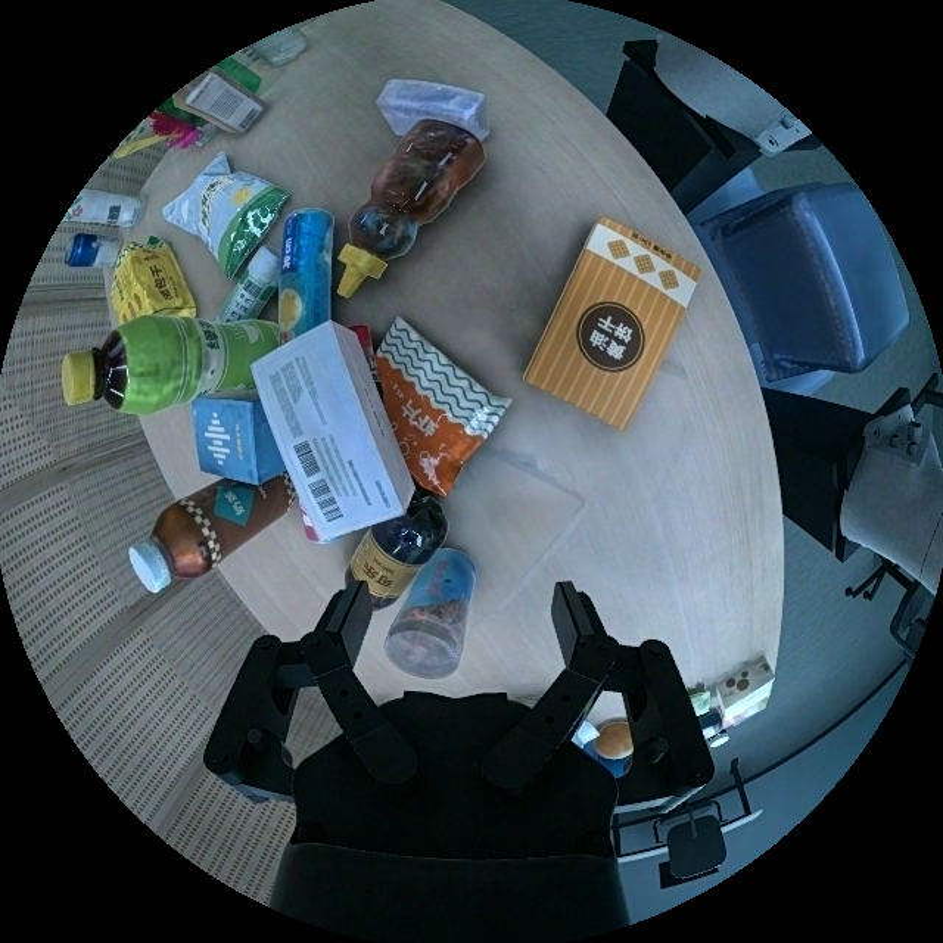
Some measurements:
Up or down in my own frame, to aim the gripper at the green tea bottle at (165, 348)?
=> Up.
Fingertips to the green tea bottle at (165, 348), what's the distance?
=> 21.7 centimeters.
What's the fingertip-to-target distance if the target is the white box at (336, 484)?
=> 10.0 centimeters.
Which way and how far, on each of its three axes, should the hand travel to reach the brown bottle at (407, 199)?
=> 3.9 centimeters left, then 22.5 centimeters up, then 9.4 centimeters forward.
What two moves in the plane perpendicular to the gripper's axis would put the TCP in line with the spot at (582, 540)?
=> 10.5 centimeters right, then 4.6 centimeters down.
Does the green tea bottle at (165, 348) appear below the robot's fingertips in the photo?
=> No.
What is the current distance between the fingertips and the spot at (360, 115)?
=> 42.2 centimeters.
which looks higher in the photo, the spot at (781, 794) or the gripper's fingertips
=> The gripper's fingertips.
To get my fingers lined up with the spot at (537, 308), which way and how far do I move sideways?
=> 5.5 centimeters right.
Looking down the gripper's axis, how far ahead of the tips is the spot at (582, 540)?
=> 12.7 centimeters.
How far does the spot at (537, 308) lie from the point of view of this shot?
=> 22.9 centimeters.
